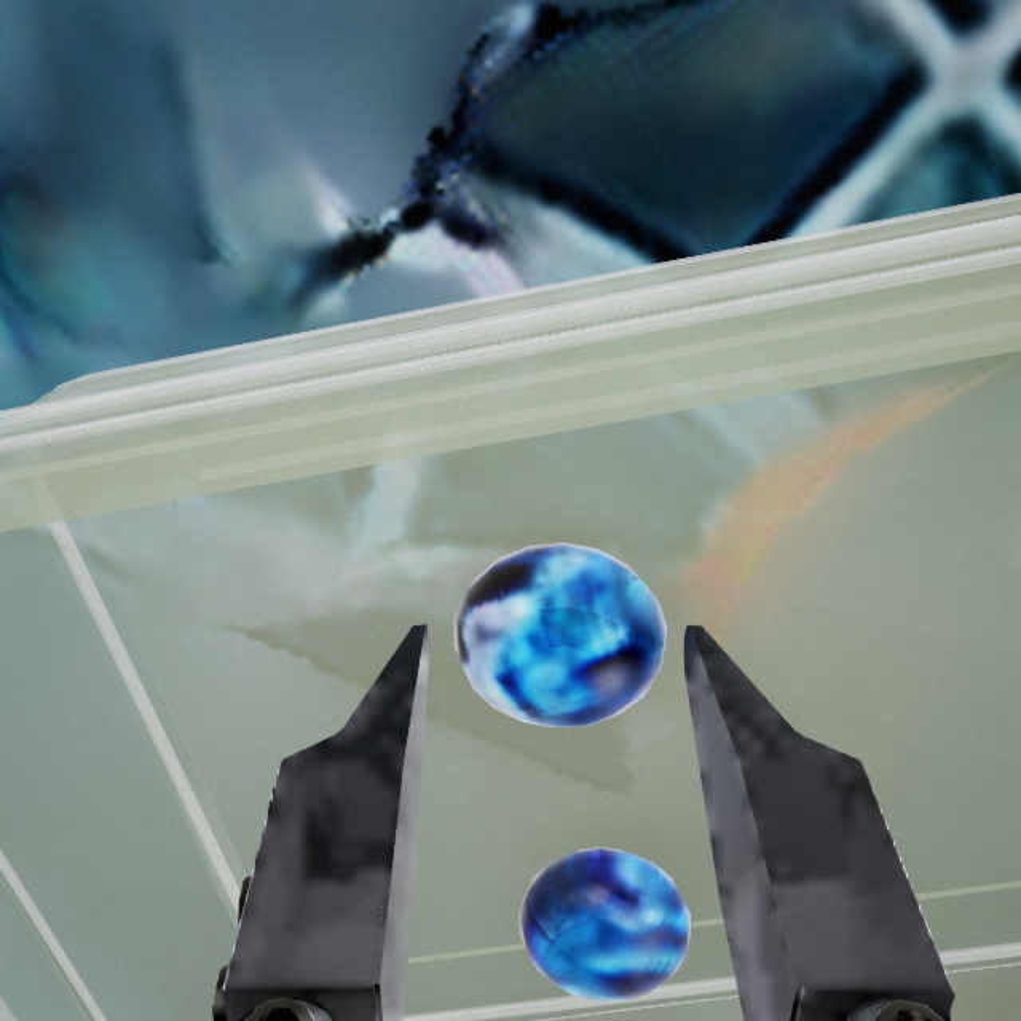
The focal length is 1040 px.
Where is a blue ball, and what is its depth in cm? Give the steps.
Position in the image: (530, 643)
Edges: (455, 634), (666, 634)
Size in pixels = 666 - 455 = 211 px
Real size ≈ 2.8 cm
Depth = focal length * real size / size in pixels = 1040 * 2.8 / 211 = 13.8 cm
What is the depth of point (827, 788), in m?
0.102
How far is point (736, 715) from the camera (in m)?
0.114
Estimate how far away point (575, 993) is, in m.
0.169
